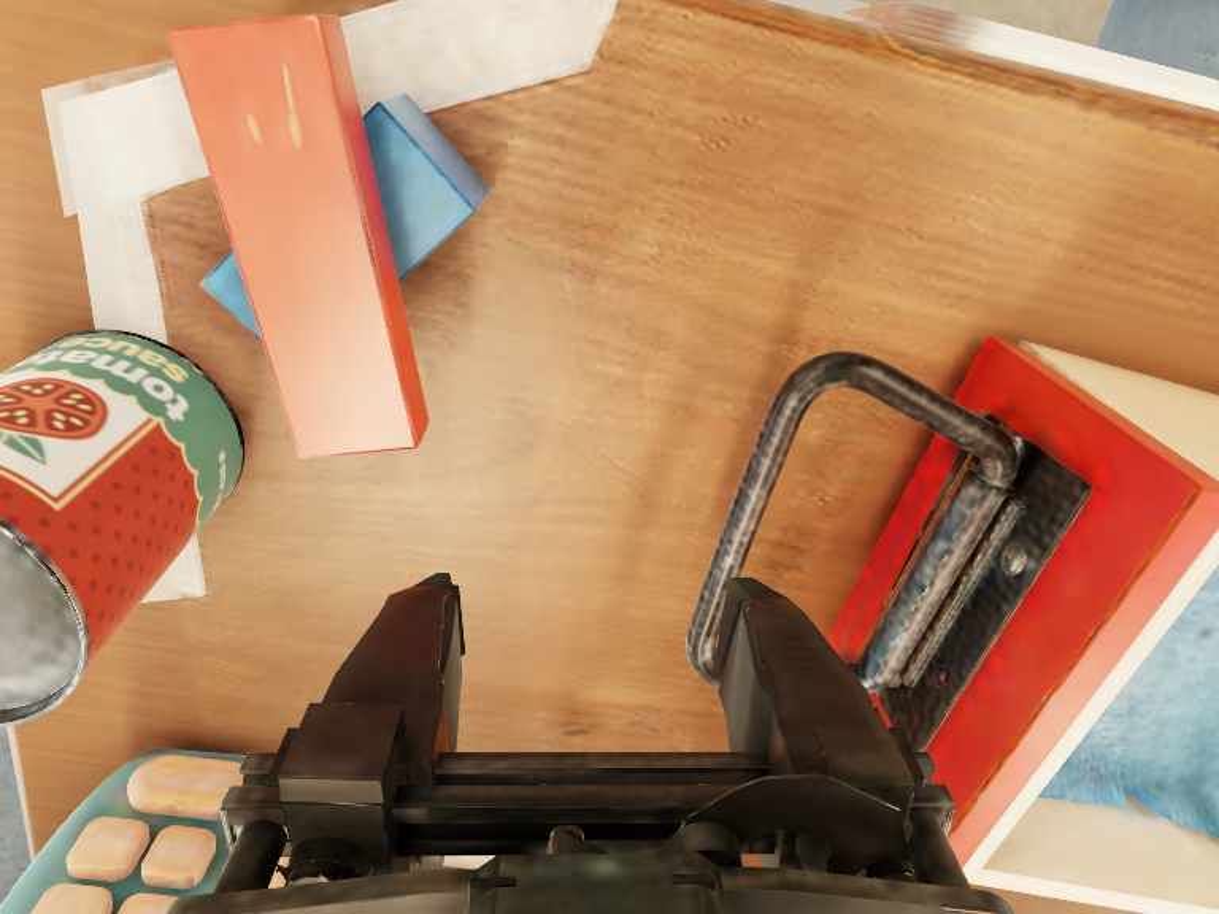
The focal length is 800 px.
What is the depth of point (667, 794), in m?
0.109
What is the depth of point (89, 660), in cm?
16.6
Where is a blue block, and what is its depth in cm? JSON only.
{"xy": [442, 188], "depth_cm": 17.1}
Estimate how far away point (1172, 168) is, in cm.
19.8
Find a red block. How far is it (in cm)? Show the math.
Location: (327, 314)
Opposite edges: (252, 20), (348, 455)
Size in pixels = sqrt((348 - 252)^2 + (455 - 20)^2) = 445 px
Actual size: about 8.7 cm
Distance = focal length * actual size / size in pixels = 800 * 8.7 / 445 = 15.6 cm
